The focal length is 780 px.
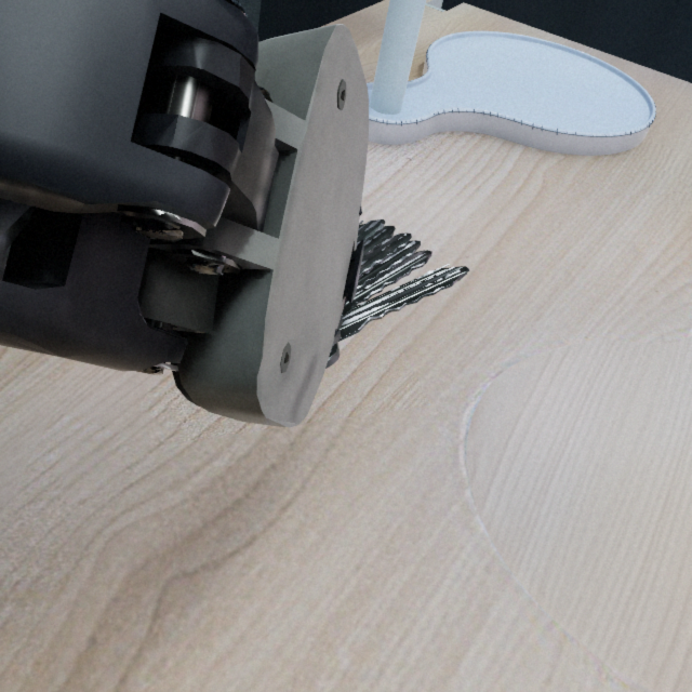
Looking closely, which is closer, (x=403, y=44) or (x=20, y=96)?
(x=20, y=96)

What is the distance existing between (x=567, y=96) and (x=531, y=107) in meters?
0.04

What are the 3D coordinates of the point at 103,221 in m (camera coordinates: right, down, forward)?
(-0.027, -0.014, 0.086)

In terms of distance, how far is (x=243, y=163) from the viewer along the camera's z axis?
80 mm

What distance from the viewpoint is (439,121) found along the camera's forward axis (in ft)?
1.64

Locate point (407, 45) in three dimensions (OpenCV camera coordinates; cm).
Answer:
(3.6, -17.6, 45.7)

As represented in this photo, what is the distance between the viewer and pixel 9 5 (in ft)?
0.21

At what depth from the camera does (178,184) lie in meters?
0.07

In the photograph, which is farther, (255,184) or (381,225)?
(381,225)

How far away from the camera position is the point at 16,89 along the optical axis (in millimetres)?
64

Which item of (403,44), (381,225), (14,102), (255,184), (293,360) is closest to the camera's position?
(14,102)

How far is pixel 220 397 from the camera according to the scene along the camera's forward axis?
0.11 m

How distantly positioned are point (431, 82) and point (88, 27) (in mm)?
499

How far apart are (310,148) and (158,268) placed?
0.03 m

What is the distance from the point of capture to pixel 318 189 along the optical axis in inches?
4.40

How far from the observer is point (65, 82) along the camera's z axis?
65 mm

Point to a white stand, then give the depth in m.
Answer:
(454, 92), 0.527 m
